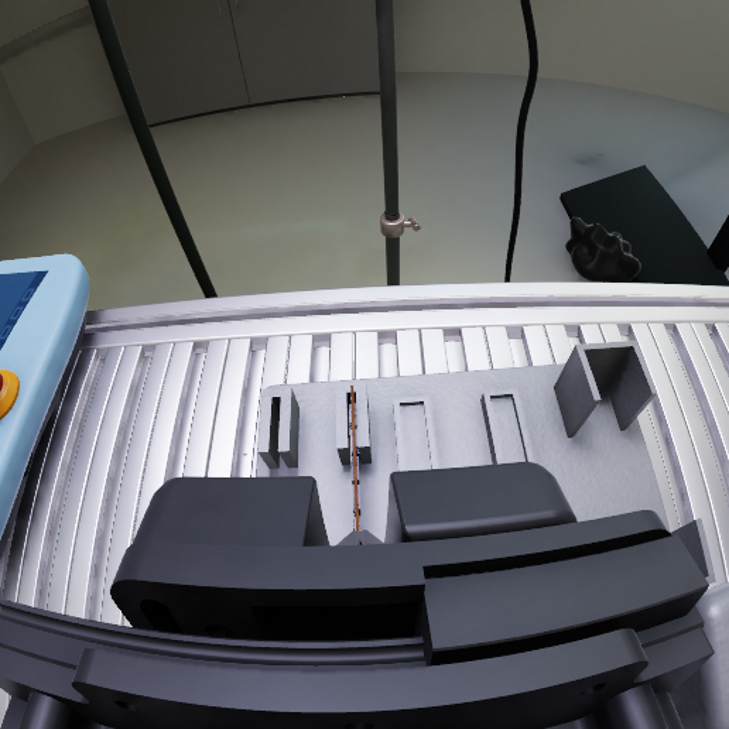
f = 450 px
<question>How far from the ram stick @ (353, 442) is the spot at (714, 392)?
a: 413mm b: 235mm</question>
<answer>b</answer>
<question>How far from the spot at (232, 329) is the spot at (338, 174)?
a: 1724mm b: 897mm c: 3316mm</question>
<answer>a</answer>
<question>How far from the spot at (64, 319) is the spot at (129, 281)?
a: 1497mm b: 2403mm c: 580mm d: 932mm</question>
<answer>a</answer>
